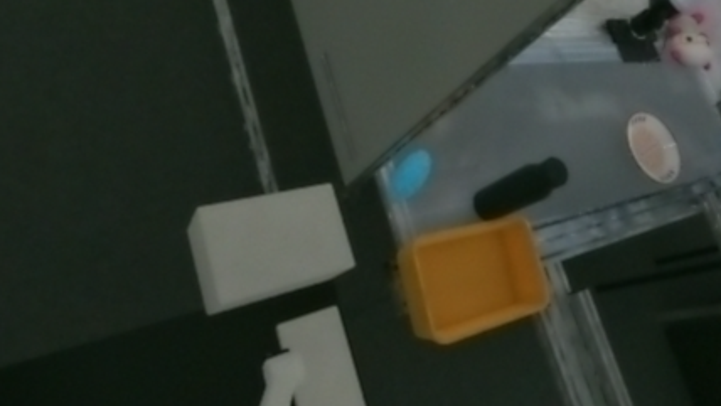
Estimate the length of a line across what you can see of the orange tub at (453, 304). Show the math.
Real size ≈ 16.5 cm
Edges: (460, 227), (485, 330)
Size in the image = √((485 − 460)² + (330 − 227)²) = 106 px
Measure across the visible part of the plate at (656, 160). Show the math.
Real size ≈ 19.9 cm
Edges: (635, 111), (671, 183)
Size in the image = √((671 − 635)² + (183 − 111)²) = 80 px
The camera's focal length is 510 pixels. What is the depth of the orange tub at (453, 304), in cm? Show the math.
Distance from the camera = focal length × real size / size in the image = 510 × 16.5 / 106 = 79.4 cm
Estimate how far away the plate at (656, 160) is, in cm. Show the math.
Distance from the camera = focal length × real size / size in the image = 510 × 19.9 / 80 = 126.9 cm
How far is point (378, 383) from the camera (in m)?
1.533
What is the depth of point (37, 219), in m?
1.251
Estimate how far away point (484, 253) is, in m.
0.927
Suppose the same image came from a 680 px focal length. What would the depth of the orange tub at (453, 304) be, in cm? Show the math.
Distance from the camera = focal length × real size / size in the image = 680 × 16.5 / 106 = 105.8 cm
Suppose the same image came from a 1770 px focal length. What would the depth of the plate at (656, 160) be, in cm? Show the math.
Distance from the camera = focal length × real size / size in the image = 1770 × 19.9 / 80 = 440.3 cm
